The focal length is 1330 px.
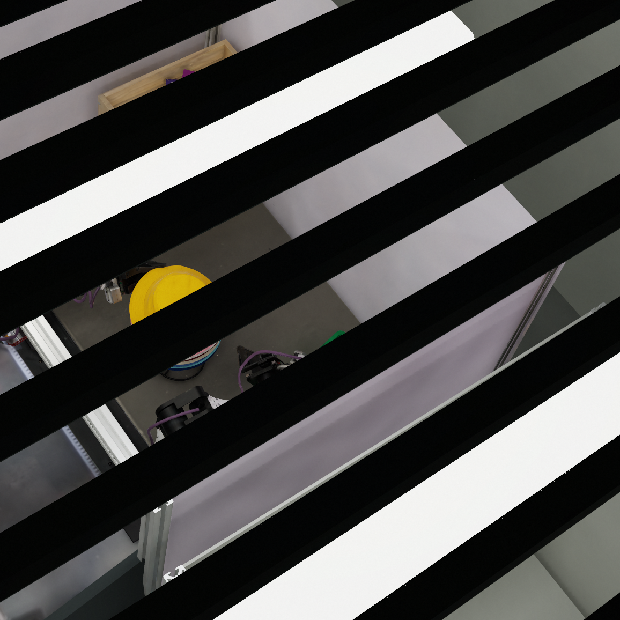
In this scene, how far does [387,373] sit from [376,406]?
15.6cm

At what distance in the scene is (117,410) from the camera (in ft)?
11.623

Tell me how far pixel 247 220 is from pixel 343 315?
41.2 cm

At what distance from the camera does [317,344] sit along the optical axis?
3.727 meters

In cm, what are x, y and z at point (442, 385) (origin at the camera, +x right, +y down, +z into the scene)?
(30.4, 17.5, 305.8)

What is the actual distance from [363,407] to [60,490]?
98.7 cm

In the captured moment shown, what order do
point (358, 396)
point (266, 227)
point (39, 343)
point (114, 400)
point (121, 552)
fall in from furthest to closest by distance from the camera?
point (266, 227), point (114, 400), point (121, 552), point (358, 396), point (39, 343)

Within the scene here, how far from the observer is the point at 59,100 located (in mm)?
3494

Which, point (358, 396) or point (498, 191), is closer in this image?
point (358, 396)

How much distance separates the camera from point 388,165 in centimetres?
328.7

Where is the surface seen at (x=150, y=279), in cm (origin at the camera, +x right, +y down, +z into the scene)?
(-40.3, -7.7, 337.3)

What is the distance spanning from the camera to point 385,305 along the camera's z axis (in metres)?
3.635

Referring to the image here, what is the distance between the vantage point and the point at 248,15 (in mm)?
3506

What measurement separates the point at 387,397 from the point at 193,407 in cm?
52.2

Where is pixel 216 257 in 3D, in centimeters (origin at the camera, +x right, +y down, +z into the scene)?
(-26.8, -15.1, 382.8)

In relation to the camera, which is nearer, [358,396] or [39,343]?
[39,343]

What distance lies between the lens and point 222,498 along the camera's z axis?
2678 mm

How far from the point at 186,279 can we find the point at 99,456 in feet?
1.752

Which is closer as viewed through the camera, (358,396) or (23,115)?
(358,396)

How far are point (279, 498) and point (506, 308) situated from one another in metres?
0.651

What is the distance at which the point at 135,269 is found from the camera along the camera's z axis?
3386 millimetres

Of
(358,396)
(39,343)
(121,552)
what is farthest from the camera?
(121,552)

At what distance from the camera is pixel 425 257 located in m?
3.346
